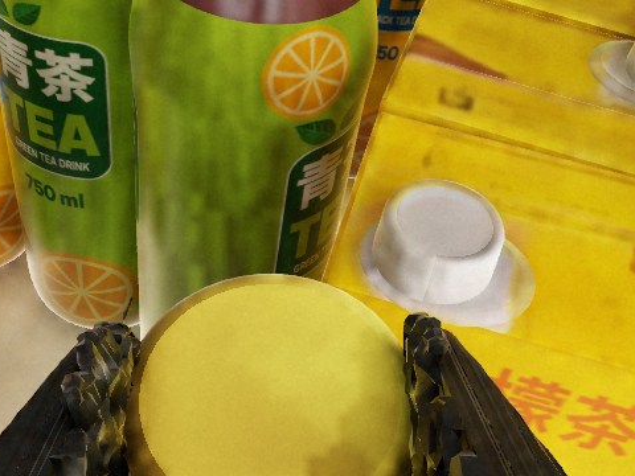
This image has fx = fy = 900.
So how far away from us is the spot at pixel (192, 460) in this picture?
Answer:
approximately 85 millimeters
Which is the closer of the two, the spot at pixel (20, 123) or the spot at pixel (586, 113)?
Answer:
the spot at pixel (586, 113)
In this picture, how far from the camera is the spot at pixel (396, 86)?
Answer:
approximately 237 millimeters
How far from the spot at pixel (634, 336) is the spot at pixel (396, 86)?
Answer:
approximately 89 millimeters
